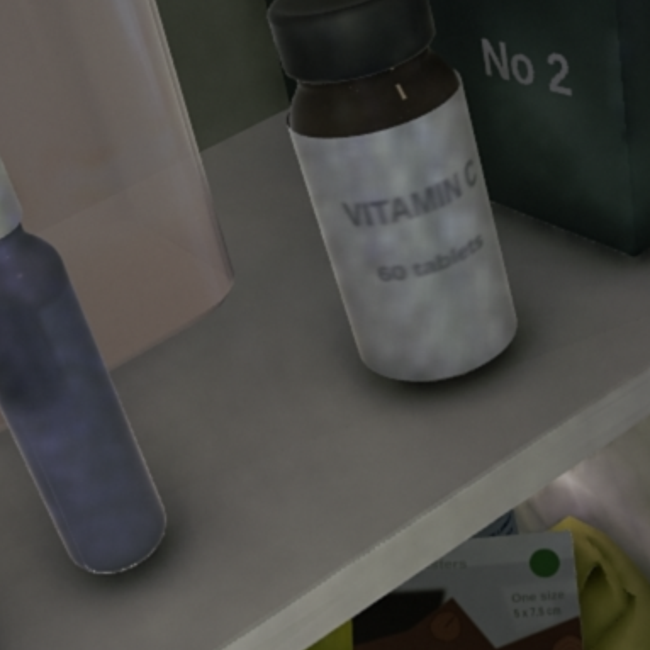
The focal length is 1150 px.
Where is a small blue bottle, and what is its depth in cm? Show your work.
Location: (70, 375)
Edge pixels: (7, 423), (111, 380)
Size in the image = sqrt((111 - 7)**2 + (423 - 380)**2) = 113 px
True size ~ 2.7 cm
Depth = focal length * true size / size in the image = 1150 * 2.7 / 113 = 27.5 cm
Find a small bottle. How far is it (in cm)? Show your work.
Location: (406, 141)
Edge pixels: (324, 243), (488, 198)
Size in the image = sqrt((488 - 324)**2 + (243 - 198)**2) = 170 px
True size ~ 4.5 cm
Depth = focal length * true size / size in the image = 1150 * 4.5 / 170 = 30.4 cm
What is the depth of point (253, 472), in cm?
31.5
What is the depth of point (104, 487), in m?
0.278
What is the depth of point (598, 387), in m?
0.304
